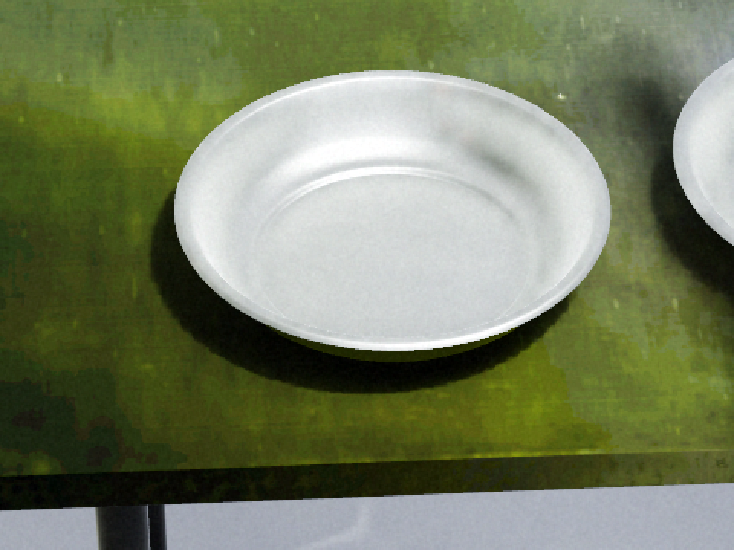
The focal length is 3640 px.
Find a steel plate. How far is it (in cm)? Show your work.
Position in the image: (320, 176)
Edges: (174, 216), (609, 216)
Size in the image = 609 − 174 = 435 px
Physical size ≈ 16.6 cm
Depth = focal length × physical size / size in the image = 3640 × 16.6 / 435 = 138.9 cm
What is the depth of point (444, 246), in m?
1.42
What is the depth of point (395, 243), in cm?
141.9
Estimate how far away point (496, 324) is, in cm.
133.9
